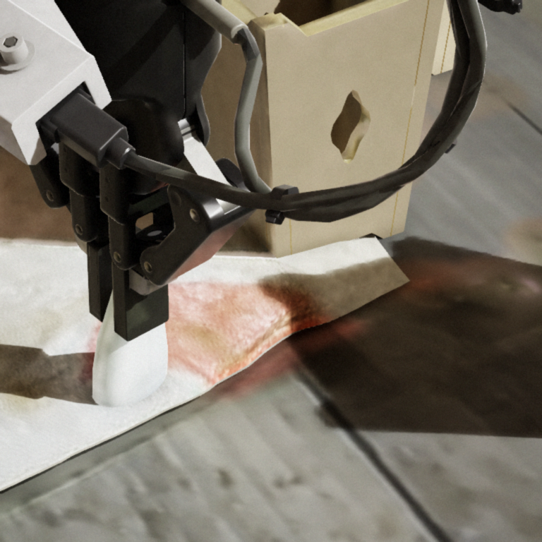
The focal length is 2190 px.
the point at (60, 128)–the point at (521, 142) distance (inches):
16.9
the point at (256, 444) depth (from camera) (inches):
35.2
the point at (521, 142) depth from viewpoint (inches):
42.1
